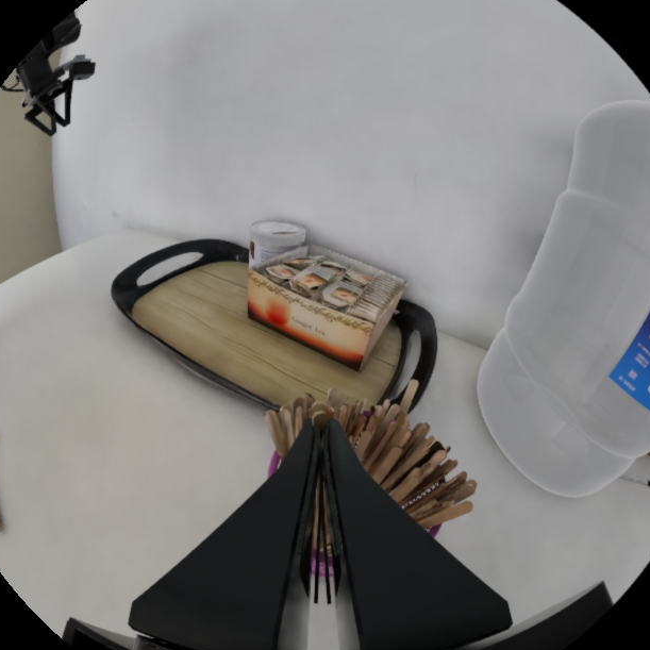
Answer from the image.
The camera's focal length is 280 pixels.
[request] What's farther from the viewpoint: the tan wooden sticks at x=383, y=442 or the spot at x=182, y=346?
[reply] the spot at x=182, y=346
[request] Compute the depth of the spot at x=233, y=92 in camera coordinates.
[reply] 0.369 meters
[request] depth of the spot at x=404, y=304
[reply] 0.432 meters
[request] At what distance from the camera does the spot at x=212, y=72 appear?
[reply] 0.358 meters
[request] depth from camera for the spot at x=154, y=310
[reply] 0.351 meters
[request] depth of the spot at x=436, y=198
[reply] 0.350 meters
